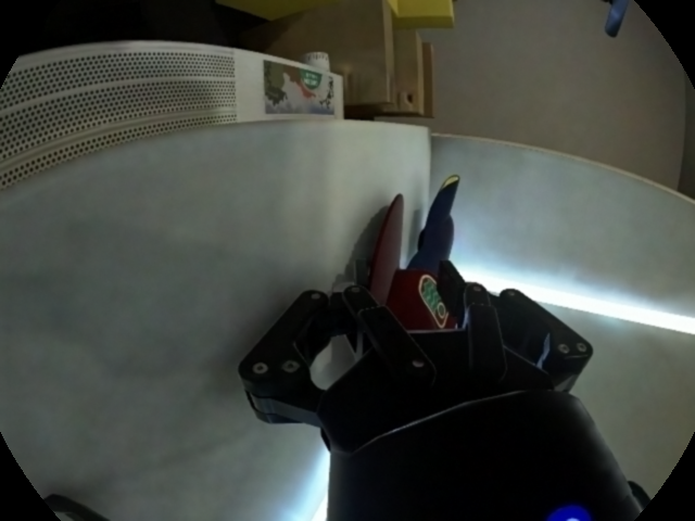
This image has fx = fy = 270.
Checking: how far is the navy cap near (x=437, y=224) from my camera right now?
15.6 inches or so.
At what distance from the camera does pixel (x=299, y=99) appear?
The depth is 13.8 inches.
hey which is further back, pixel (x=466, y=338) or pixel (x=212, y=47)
Pixel (x=212, y=47) is the more distant one.
